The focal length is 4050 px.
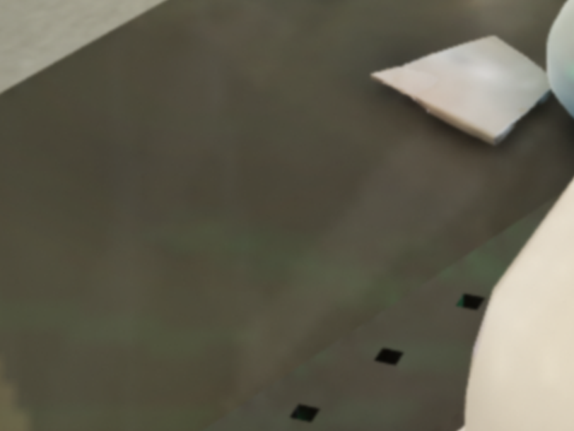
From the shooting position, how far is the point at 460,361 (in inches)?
32.93

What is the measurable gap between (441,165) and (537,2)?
0.250 ft

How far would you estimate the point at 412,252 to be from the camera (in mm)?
902

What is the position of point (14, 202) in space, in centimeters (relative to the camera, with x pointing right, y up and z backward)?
(-6.2, 0.3, -93.0)

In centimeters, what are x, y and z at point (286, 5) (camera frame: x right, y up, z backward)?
(0.0, 5.1, -99.7)

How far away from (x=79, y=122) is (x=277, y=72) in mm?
50

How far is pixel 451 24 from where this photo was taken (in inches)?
38.76

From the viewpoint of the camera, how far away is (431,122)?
947 mm

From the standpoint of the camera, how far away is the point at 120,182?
934 mm

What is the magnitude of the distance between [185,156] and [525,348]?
28.9 cm

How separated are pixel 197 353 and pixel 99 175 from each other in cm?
7.8

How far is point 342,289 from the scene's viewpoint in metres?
0.891

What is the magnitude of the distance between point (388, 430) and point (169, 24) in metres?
0.203

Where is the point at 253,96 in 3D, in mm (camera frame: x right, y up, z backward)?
(-8, 28, -962)

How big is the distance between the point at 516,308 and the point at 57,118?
0.309 metres

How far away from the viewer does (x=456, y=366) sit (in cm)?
83.5

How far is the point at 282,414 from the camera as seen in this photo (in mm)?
825

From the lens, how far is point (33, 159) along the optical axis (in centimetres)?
94.5
